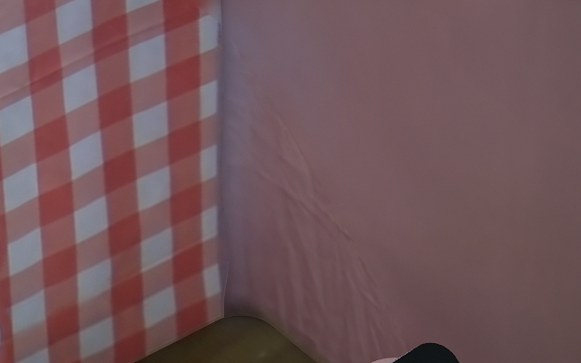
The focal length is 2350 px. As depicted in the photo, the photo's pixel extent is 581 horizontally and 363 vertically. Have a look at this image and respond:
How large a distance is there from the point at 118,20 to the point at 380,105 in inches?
10.22

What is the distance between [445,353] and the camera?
1.425m

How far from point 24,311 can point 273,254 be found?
0.941 feet

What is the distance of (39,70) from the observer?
2.171 metres

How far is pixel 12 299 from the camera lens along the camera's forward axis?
90.44 inches

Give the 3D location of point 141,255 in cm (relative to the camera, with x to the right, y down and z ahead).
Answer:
(-15.2, 7.5, 238.9)

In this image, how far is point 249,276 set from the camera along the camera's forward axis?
2.500 m

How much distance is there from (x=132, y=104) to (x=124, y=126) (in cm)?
2.3

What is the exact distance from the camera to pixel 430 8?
6.867 ft

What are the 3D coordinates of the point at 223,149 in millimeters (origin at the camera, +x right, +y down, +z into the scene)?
(-68, -33, 2389)

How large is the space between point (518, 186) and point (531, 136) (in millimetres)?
62

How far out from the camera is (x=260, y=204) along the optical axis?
95.02 inches

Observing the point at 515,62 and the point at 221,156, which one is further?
the point at 221,156

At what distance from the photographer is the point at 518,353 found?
219.3 cm

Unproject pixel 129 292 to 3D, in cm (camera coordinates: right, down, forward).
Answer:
(-16.5, 11.4, 240.6)

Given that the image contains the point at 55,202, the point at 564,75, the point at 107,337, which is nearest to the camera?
the point at 564,75

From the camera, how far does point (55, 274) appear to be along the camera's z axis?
7.610 ft

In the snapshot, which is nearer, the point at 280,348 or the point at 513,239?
the point at 513,239

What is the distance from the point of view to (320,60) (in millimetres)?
2253

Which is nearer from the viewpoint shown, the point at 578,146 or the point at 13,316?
the point at 578,146

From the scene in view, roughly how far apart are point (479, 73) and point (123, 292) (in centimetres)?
51.3

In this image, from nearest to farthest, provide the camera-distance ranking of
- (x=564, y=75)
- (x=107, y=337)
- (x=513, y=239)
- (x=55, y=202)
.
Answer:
(x=564, y=75)
(x=513, y=239)
(x=55, y=202)
(x=107, y=337)

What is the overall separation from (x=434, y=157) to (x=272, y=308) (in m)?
0.400
